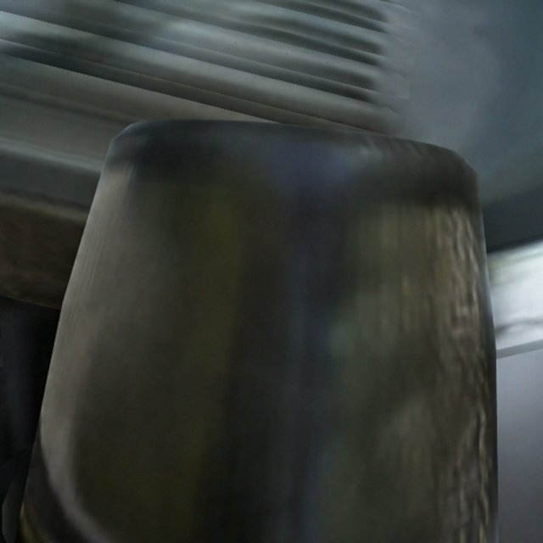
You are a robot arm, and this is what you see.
Input: Whether pixel (x=75, y=232) is to the gripper's right. Format: JSON
Output: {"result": false}
Input: Need to align with pixel (x=148, y=8): what's my horizontal and vertical correction in inches? Format: JSON Positive means right and up.
Output: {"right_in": -1.7, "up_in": 1.5}
Input: For pixel (x=452, y=24), what's the left/right correction for the gripper in inches? Format: JSON Count right as positive.
Output: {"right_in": 1.8}
Input: My camera shows pixel (x=452, y=24); should I move up or down in this frame to point straight at it? Format: JSON
Output: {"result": "up"}
